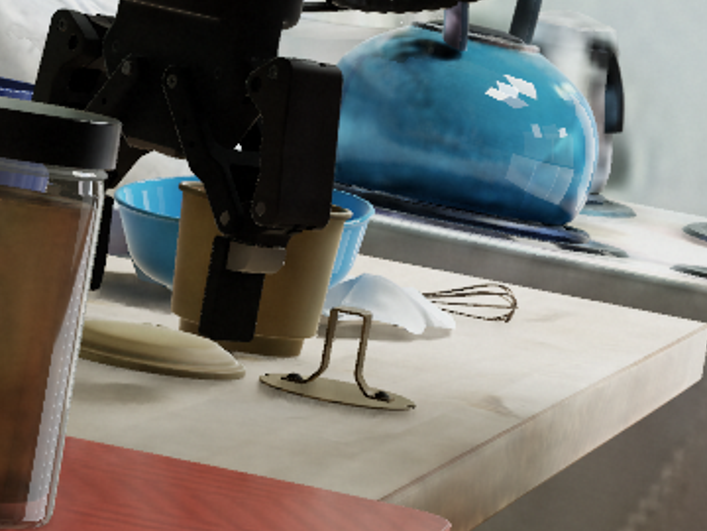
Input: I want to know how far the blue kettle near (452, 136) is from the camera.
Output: The blue kettle near (452, 136) sits about 205.2 centimetres away.
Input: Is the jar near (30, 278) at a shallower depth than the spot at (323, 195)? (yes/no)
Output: yes
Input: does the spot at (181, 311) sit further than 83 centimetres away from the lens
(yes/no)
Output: yes
